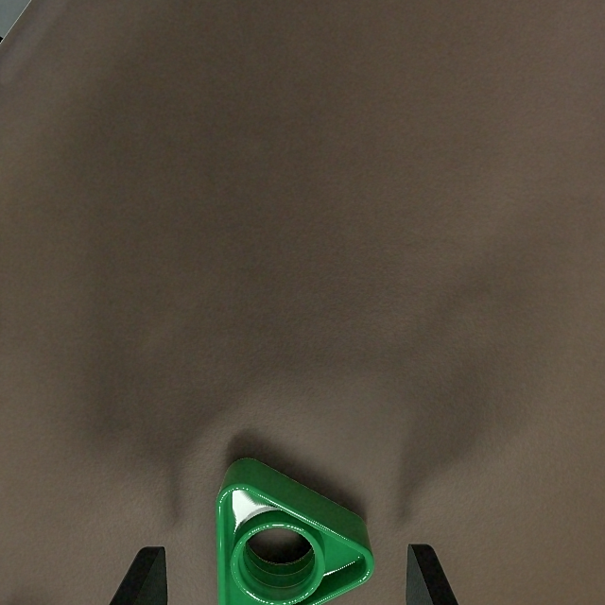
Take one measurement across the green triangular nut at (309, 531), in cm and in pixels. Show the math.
Real size ≈ 4.5 cm
Endpoints: (216, 531), (367, 531)
Apparent size = 367 - 216 = 151 px
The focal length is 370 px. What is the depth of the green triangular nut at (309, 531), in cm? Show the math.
Depth = focal length * real size / apparent size = 370 * 4.5 / 151 = 11.0 cm
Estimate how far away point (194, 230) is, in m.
0.111
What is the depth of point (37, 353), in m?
0.116
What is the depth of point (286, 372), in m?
0.116
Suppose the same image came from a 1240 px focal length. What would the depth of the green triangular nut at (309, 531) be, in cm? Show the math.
Depth = focal length * real size / apparent size = 1240 * 4.5 / 151 = 37.0 cm
